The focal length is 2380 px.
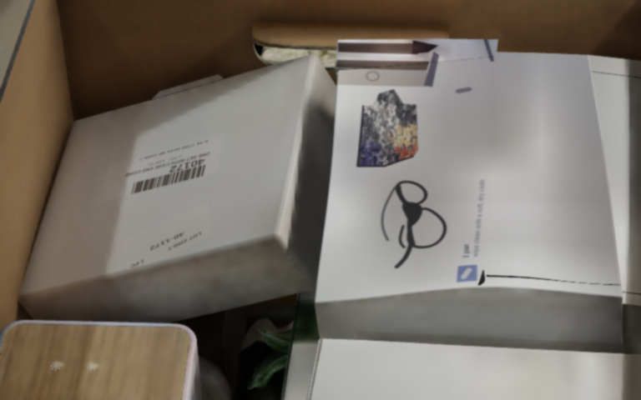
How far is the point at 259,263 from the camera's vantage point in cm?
115.2

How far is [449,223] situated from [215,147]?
6.03 inches

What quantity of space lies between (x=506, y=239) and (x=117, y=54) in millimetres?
274

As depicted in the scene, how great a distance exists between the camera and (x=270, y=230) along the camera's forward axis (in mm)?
1141

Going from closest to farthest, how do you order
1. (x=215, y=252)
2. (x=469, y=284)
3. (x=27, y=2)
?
(x=469, y=284) → (x=215, y=252) → (x=27, y=2)

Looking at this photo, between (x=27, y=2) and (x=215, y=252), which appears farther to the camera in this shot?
(x=27, y=2)

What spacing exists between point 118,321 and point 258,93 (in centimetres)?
13.8

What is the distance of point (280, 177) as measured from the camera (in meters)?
1.17

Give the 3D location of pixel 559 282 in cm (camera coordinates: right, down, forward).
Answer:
(10.9, 3.7, 108.1)

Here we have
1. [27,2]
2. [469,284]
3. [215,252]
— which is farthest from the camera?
[27,2]

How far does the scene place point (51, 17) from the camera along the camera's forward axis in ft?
4.06

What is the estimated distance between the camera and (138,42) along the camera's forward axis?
1.26m

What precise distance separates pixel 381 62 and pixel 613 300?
19.1cm

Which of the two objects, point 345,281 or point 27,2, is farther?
point 27,2

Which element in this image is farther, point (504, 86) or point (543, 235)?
point (504, 86)

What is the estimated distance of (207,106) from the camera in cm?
123.9

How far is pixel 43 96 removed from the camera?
1.23 meters

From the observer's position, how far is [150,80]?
1279mm

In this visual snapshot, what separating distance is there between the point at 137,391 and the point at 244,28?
0.739 ft

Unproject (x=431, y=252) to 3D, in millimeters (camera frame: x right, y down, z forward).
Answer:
(51, 24, 1101)

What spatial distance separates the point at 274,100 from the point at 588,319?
0.22m

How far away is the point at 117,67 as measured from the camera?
1275 millimetres

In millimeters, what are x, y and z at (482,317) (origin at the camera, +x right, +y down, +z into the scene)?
(74, 54, 1093)
